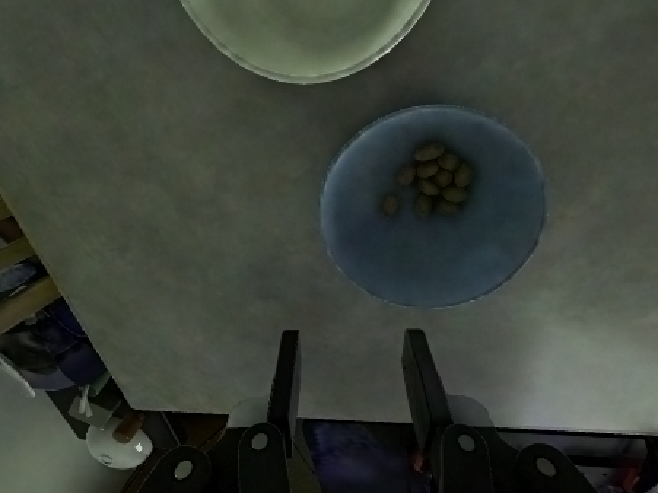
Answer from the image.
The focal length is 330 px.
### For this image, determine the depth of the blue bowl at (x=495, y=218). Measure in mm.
Around 259 millimetres.

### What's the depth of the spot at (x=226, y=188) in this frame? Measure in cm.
Maybe 32 centimetres.

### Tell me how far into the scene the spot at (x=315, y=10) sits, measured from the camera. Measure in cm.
The camera is 23 centimetres from the spot at (x=315, y=10).

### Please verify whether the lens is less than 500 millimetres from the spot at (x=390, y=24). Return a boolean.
True

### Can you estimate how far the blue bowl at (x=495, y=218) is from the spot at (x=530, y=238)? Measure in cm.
It's about 4 centimetres.

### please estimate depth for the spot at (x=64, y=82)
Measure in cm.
Roughly 30 centimetres.

